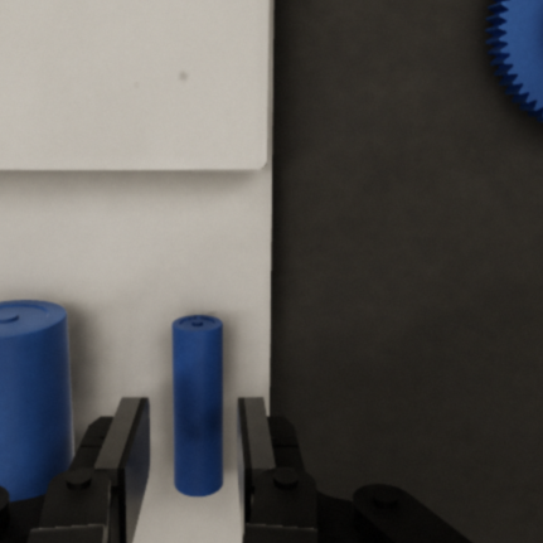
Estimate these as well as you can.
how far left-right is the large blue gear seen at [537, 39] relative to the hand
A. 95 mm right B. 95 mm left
A
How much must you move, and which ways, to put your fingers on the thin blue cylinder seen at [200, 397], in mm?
2 mm right; 4 mm up; 18 mm forward
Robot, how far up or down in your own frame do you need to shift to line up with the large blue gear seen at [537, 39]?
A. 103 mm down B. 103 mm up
B
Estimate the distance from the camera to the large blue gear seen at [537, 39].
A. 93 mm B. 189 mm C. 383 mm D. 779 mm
B
